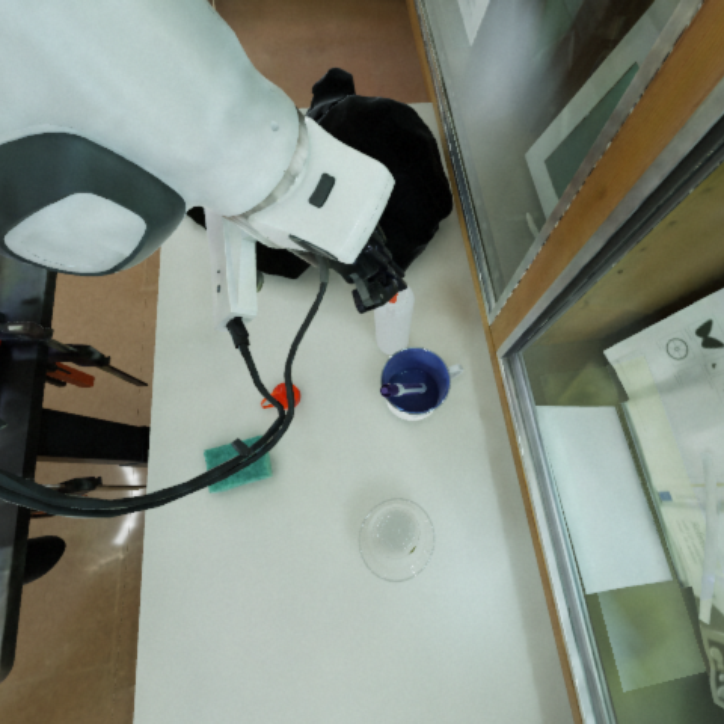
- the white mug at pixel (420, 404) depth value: 577mm
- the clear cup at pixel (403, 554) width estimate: 96mm
